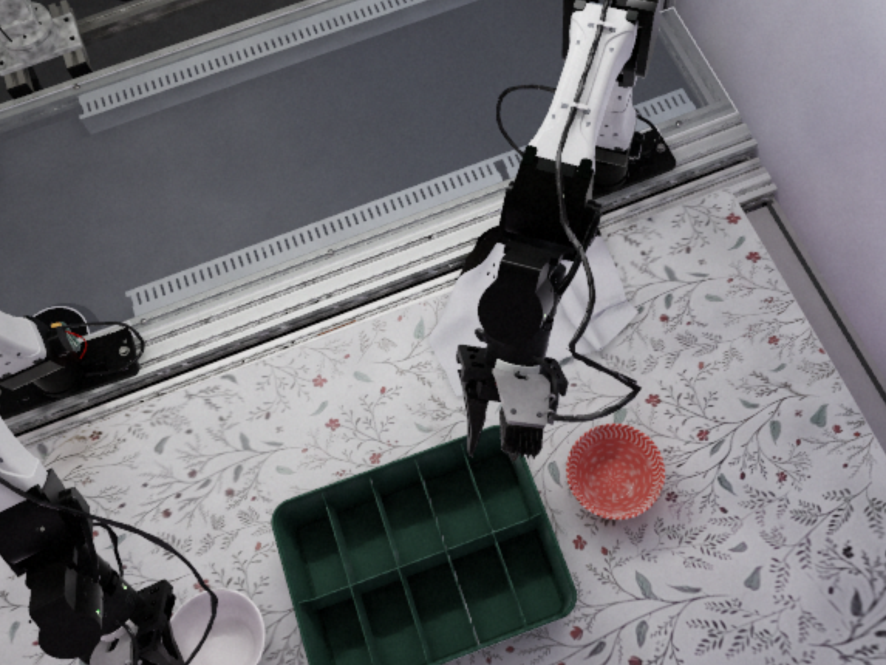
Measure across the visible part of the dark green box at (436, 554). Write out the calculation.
Physical span ~ 31.1 cm
Endpoints: (293, 608), (547, 513)
Span in pixels = sqrt((547 - 293)**2 + (608 - 513)**2) = 271 px
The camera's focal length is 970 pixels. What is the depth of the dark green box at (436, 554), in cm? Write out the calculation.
Depth = focal length * physical span / span in pixels = 970 * 31.1 / 271 = 111.3 cm
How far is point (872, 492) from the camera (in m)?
1.200
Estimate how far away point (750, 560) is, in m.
1.174
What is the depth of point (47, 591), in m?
0.930
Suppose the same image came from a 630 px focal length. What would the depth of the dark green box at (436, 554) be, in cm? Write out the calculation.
Depth = focal length * physical span / span in pixels = 630 * 31.1 / 271 = 72.3 cm
